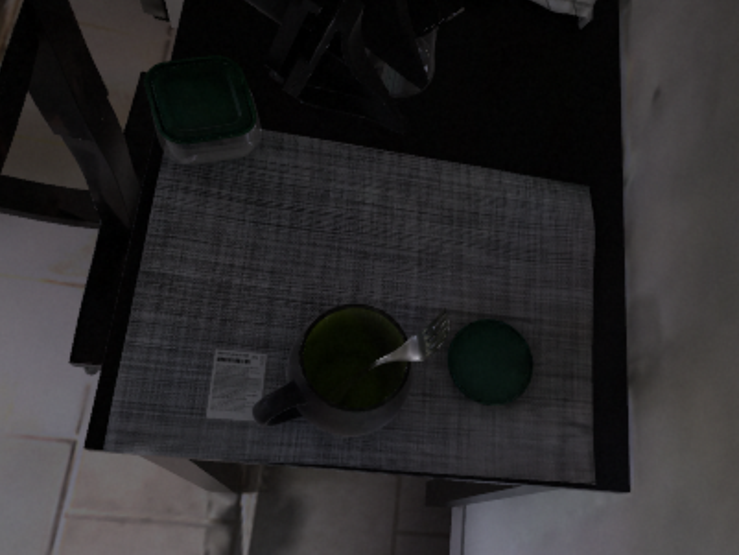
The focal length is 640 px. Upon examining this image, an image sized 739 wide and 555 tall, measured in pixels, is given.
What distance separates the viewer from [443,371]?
24.14 inches

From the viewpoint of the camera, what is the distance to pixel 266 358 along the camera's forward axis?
59.8 centimetres

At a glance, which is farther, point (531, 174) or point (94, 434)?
point (531, 174)

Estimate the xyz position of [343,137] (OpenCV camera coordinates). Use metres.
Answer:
(-0.024, -0.144, 0.699)

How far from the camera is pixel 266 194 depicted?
661mm

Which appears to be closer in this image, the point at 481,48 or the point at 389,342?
the point at 389,342

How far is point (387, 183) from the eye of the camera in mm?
683

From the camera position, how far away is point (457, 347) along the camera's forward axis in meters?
0.62

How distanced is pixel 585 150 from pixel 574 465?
362 millimetres

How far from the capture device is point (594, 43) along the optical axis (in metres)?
0.80

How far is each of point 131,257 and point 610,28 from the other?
622 mm

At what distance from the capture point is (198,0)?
0.74 m

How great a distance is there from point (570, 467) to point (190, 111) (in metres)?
0.49

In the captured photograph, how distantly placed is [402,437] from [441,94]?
385mm

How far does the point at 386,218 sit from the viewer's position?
66.8 centimetres

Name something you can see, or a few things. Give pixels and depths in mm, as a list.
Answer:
- silver fork [415, 349]: 495 mm
- dark green disc [487, 347]: 625 mm

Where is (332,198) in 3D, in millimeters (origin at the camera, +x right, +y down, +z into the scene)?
(-35, -78, 669)

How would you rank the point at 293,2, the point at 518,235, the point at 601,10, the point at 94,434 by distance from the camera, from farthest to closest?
the point at 601,10, the point at 518,235, the point at 94,434, the point at 293,2
